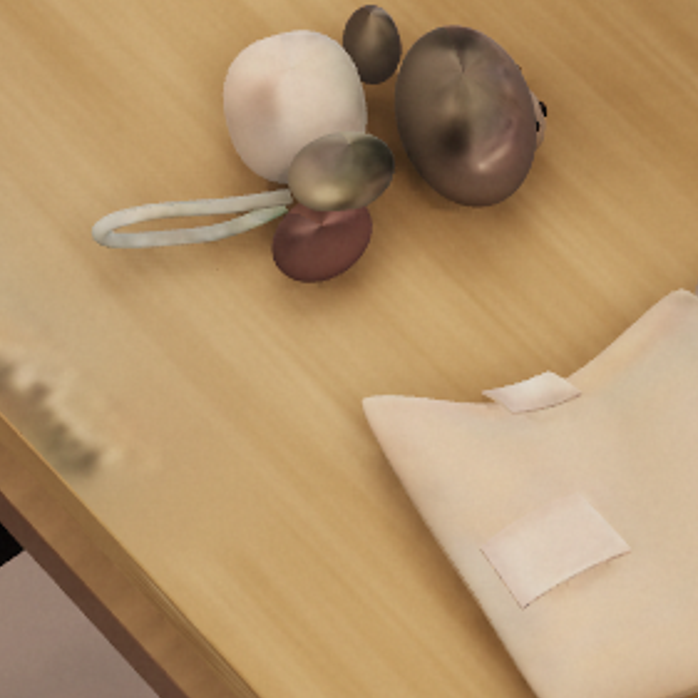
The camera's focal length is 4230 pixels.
i need the depth for pixel (x=542, y=689)
a: 37 cm
b: 77 cm
Answer: b
From pixel (x=679, y=478), how far is pixel (x=525, y=130)?
a: 2 cm
b: 8 cm
c: 4 cm
d: 1 cm
Answer: b
In this picture, how far from the camera is pixel (x=259, y=53)?
a: 83 cm
b: 45 cm
Answer: a
Report the point-to-point distance between pixel (x=483, y=443) and pixel (x=542, y=689).
a: 20 cm
b: 10 cm
c: 5 cm
d: 39 cm
Answer: c
